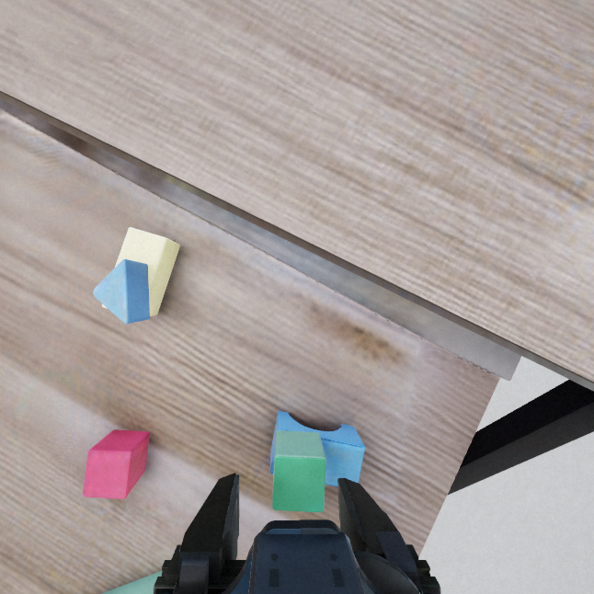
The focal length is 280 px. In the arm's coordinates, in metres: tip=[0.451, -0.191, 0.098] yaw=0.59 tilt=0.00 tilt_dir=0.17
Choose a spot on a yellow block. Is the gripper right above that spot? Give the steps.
Yellow block: at (161, 256)
Spot straight below the gripper: (288, 485)
Error right in the image ≈ -0.088 m
Error up in the image ≈ 0.134 m
Image right, in the arm's axes = (cos(yaw), sin(yaw)) = (cos(0.59), sin(0.59)) = (0.831, 0.556)
Image up, in the arm's axes = (-sin(yaw), cos(yaw)) = (-0.556, 0.831)
Move = error right * image right + error up * image up = -0.088 * (0.831, 0.556) + 0.134 * (-0.556, 0.831) = (-0.148, 0.062) m
Goal = tip + move = (0.451, -0.191) + (-0.148, 0.062) = (0.303, -0.129) m
Distance to move = sqrt((-0.148)^2 + 0.062^2) = 0.160 m
Lined up (within 0.02 m)? 0.160 >= 0.02, so no
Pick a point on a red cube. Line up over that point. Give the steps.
Red cube: at (104, 478)
Spot straight below the gripper: (288, 485)
Error right in the image ≈ -0.122 m
Error up in the image ≈ -0.015 m, after correcting for the viewing angle (in raw pixels, the point is above the landing spot)
Image right, in the arm's axes = (cos(yaw), sin(yaw)) = (cos(0.59), sin(0.59)) = (0.831, 0.556)
Image up, in the arm's axes = (-sin(yaw), cos(yaw)) = (-0.556, 0.831)
Move = error right * image right + error up * image up = -0.122 * (0.831, 0.556) + (-0.015) * (-0.556, 0.831) = (-0.093, -0.080) m
Goal = tip + move = (0.451, -0.191) + (-0.093, -0.080) = (0.358, -0.271) m
Distance to move = sqrt((-0.093)^2 + (-0.080)^2) = 0.123 m
Lined up already (within 0.02 m)? 0.123 >= 0.02, so no
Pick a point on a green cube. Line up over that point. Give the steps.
Green cube: at (303, 450)
Spot straight below the gripper: (288, 485)
Error right in the image ≈ 0.009 m
Error up in the image ≈ 0.016 m
Image right, in the arm's axes = (cos(yaw), sin(yaw)) = (cos(0.59), sin(0.59)) = (0.831, 0.556)
Image up, in the arm's axes = (-sin(yaw), cos(yaw)) = (-0.556, 0.831)
Move = error right * image right + error up * image up = 0.009 * (0.831, 0.556) + 0.016 * (-0.556, 0.831) = (-0.001, 0.018) m
Goal = tip + move = (0.451, -0.191) + (-0.001, 0.018) = (0.450, -0.173) m
Distance to move = sqrt((-0.001)^2 + 0.018^2) = 0.018 m
Lined up already (within 0.02 m)? 0.018 < 0.02, so yes
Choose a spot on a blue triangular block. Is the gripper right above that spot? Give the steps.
Blue triangular block: at (127, 299)
Spot straight below the gripper: (288, 485)
Error right in the image ≈ -0.095 m
Error up in the image ≈ 0.104 m
Image right, in the arm's axes = (cos(yaw), sin(yaw)) = (cos(0.59), sin(0.59)) = (0.831, 0.556)
Image up, in the arm's axes = (-sin(yaw), cos(yaw)) = (-0.556, 0.831)
Move = error right * image right + error up * image up = -0.095 * (0.831, 0.556) + 0.104 * (-0.556, 0.831) = (-0.137, 0.034) m
Goal = tip + move = (0.451, -0.191) + (-0.137, 0.034) = (0.314, -0.157) m
Distance to move = sqrt((-0.137)^2 + 0.034^2) = 0.141 m
Lined up (within 0.02 m)? 0.141 >= 0.02, so no
